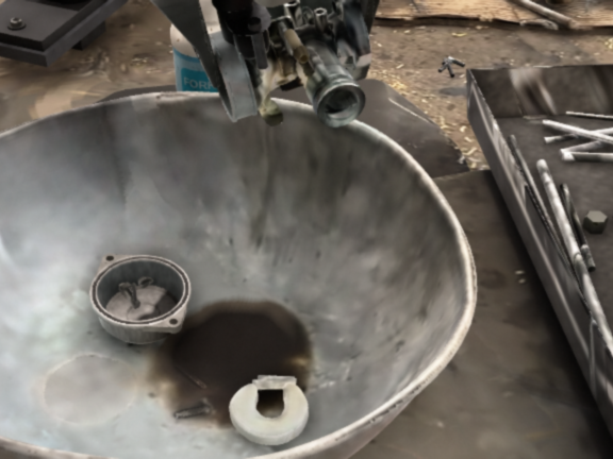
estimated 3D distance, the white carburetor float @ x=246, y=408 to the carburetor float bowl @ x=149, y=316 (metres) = 0.094
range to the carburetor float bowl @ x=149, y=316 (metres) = 0.526
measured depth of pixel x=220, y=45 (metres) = 0.412
